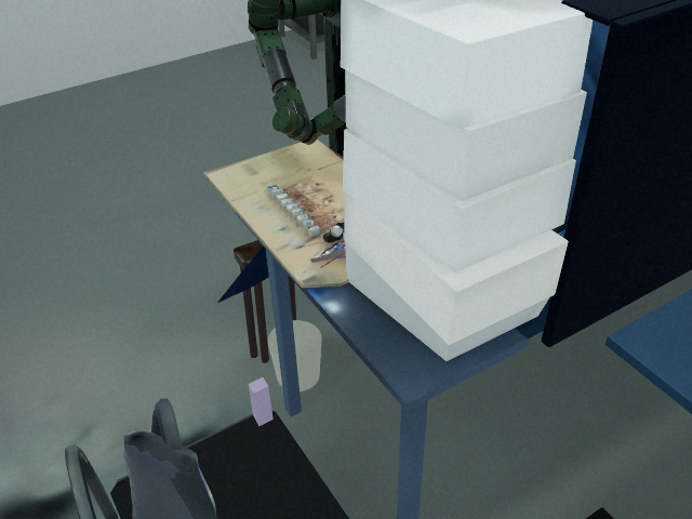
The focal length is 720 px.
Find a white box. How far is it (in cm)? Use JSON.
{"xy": [439, 215], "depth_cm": 120.7}
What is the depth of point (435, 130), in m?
1.150
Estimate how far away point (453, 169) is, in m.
1.151
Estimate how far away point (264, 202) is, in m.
1.827
